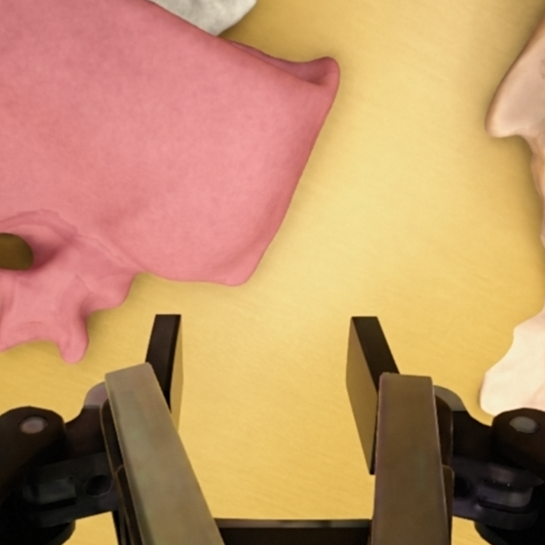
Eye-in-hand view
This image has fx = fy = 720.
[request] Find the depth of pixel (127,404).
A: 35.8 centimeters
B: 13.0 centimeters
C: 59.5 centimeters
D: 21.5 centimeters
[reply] B
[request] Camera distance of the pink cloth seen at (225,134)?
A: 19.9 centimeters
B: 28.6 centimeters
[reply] B
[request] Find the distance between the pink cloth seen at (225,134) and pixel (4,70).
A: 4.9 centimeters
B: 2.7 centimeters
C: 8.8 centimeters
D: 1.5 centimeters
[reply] C
